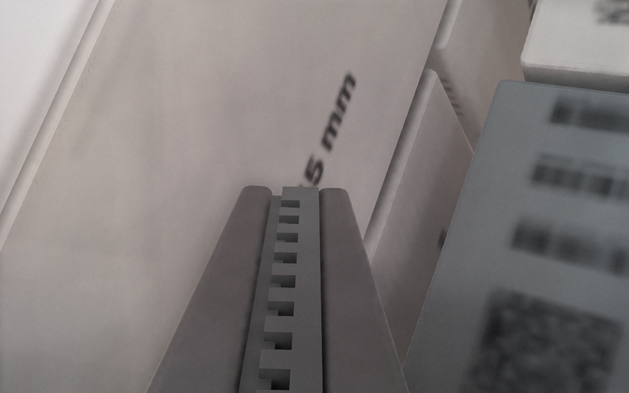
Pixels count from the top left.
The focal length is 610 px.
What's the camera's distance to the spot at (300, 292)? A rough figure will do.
5 centimeters.

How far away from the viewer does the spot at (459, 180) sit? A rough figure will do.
Depth: 17 centimeters.

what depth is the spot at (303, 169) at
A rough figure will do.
10 centimeters or so.

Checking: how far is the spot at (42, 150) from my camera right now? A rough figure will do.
Depth: 6 centimeters.

